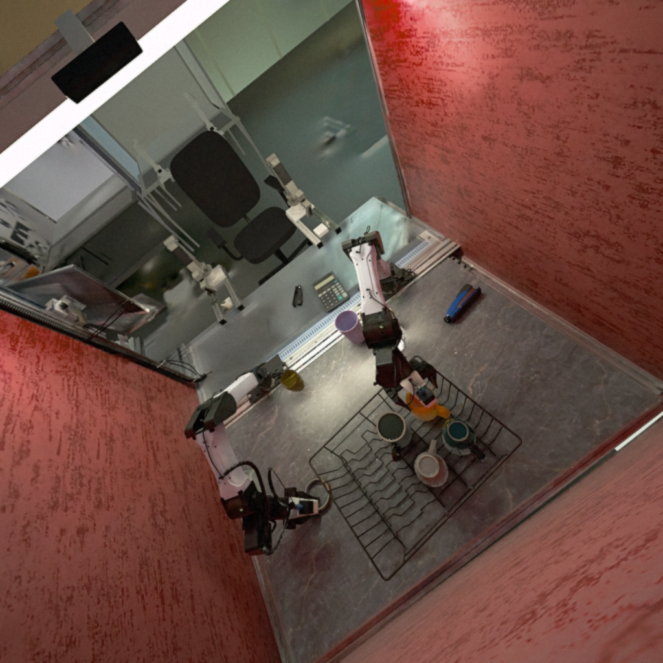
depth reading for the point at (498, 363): 88 centimetres
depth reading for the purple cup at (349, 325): 110 centimetres
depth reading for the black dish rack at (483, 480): 67 centimetres
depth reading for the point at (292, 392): 112 centimetres
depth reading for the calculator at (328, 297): 124 centimetres
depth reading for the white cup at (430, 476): 70 centimetres
